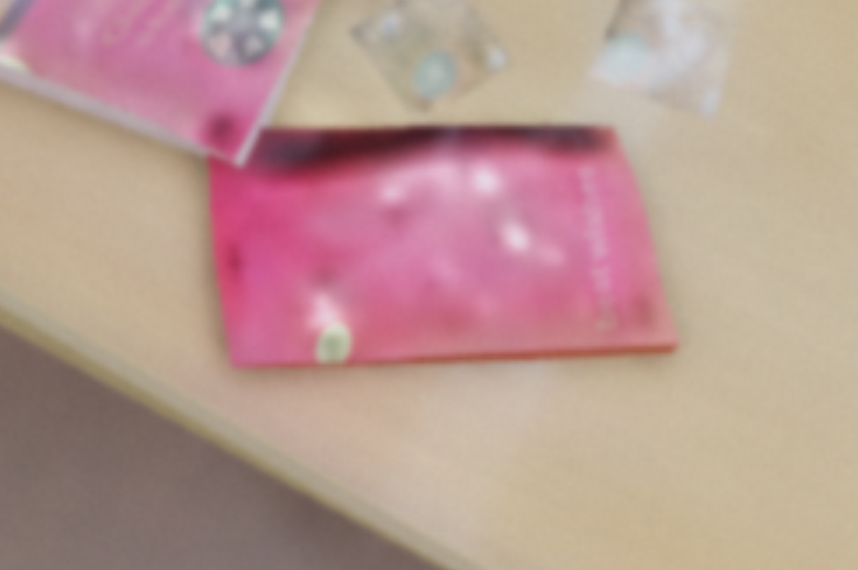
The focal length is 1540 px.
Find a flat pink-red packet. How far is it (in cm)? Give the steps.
Pixel: (457, 285)
Edge pixels: (214, 246), (654, 246)
Apparent span = 654 - 214 = 440 px
Real span ≈ 20.7 cm
Depth = focal length * real span / apparent span = 1540 * 20.7 / 440 = 72.5 cm
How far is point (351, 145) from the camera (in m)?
0.739
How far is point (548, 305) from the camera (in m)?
0.706
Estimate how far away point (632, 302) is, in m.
0.711
